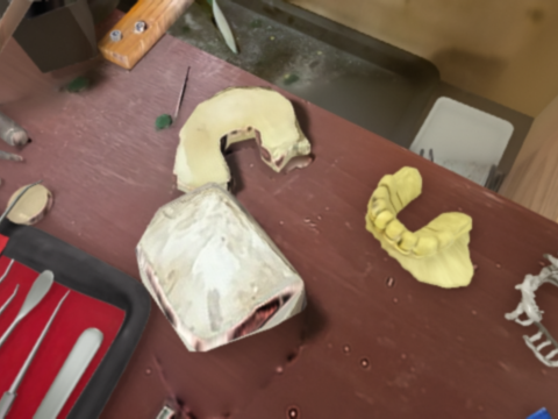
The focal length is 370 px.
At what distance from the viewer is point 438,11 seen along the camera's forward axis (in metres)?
0.374

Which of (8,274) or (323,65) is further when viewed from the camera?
(323,65)

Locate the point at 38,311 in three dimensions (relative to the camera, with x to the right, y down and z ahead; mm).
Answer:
(-109, 46, 167)

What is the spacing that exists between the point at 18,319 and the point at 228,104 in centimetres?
14.3

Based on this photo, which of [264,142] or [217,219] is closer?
[217,219]

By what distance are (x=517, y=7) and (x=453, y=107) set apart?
10.3 centimetres

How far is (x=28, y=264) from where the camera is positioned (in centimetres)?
17.3

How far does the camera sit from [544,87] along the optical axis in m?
0.377

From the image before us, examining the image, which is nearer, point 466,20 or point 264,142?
point 264,142

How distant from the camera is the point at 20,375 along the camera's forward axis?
153mm

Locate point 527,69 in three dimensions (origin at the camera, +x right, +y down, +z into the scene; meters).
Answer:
(0.241, -0.136, 0.372)

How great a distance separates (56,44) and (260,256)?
179mm

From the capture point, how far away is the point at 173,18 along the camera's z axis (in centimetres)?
24.3

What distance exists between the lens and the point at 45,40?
206mm

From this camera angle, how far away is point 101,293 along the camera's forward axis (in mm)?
164

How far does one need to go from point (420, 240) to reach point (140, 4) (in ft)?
0.736

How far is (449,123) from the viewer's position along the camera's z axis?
40.6 cm
